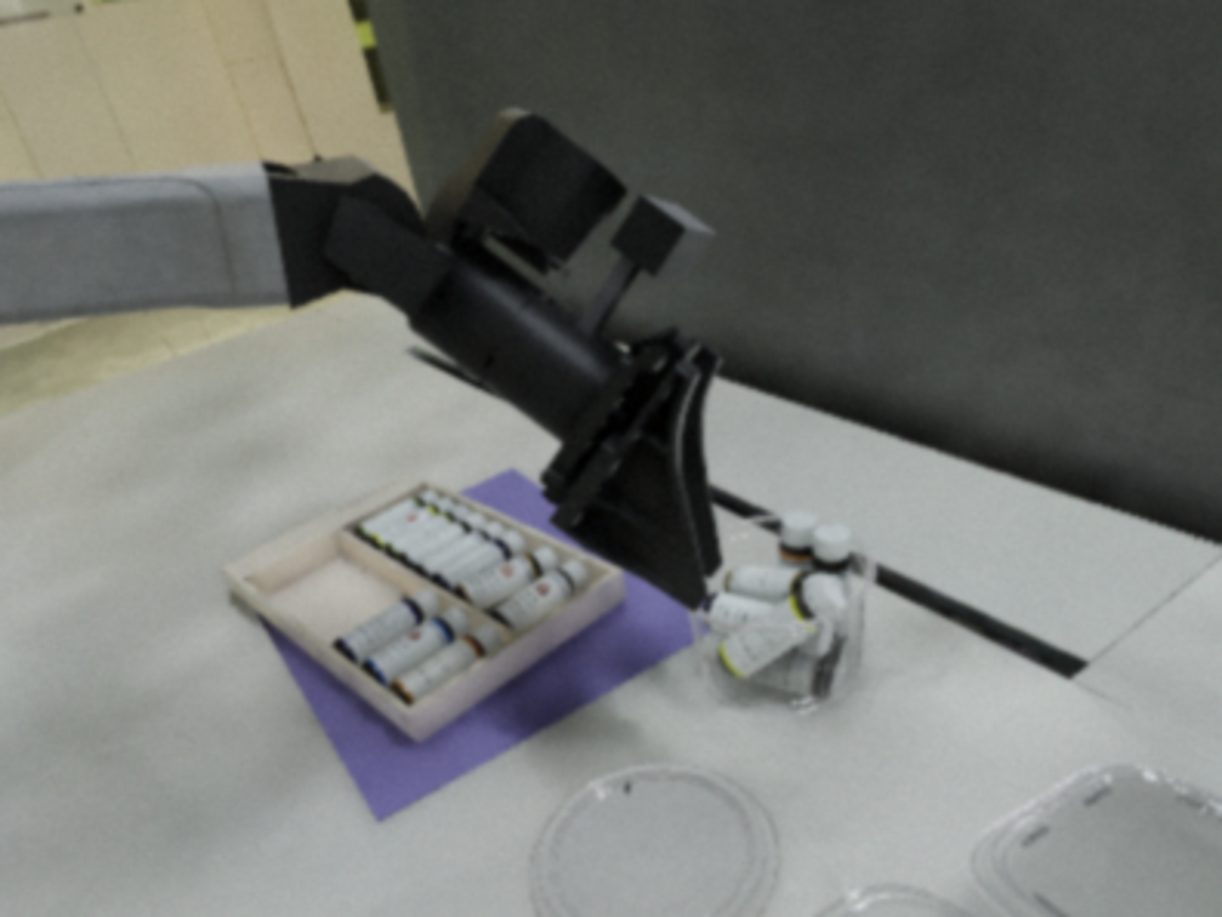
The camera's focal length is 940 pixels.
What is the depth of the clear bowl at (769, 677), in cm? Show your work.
Real size ≈ 10.2 cm
Edge pixels: (706, 681), (863, 606)
Apparent size = sqrt((863 - 706)^2 + (681 - 606)^2) = 174 px
Distance = focal length * real size / apparent size = 940 * 10.2 / 174 = 55.1 cm
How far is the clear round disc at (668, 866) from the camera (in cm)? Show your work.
Real size ≈ 12.2 cm
Edge pixels: (530, 866), (776, 866)
Apparent size = 776 - 530 = 246 px
Distance = focal length * real size / apparent size = 940 * 12.2 / 246 = 46.6 cm
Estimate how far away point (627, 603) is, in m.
0.663
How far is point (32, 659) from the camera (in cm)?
74.1
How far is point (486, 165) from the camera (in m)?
0.439
